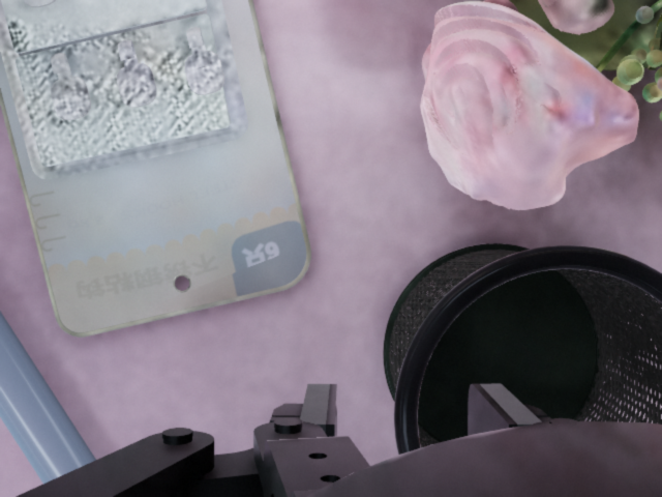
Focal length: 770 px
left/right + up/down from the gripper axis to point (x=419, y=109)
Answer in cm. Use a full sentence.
The in-plane displacement from the gripper axis to point (x=419, y=109) amounts to 1.7 cm to the right and 8.9 cm up.
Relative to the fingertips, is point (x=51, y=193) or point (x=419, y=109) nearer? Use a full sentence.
When point (x=51, y=193) and point (x=419, y=109) are compared by distance to the fingertips, the closer is point (x=419, y=109).
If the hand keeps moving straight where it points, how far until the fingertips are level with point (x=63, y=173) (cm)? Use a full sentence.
The forward distance from the fingertips along the gripper's axis to point (x=63, y=173) is 12.5 cm.
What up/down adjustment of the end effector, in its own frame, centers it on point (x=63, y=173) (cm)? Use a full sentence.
Aligning the fingers with point (x=63, y=173), as seen in the wrist camera, takes a vertical move of 6.4 cm up.
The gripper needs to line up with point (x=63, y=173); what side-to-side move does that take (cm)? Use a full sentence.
Measured left/right from the fingertips, point (x=63, y=173) sits 11.8 cm to the left.
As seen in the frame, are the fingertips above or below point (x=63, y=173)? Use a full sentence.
In the frame, the fingertips are below point (x=63, y=173).
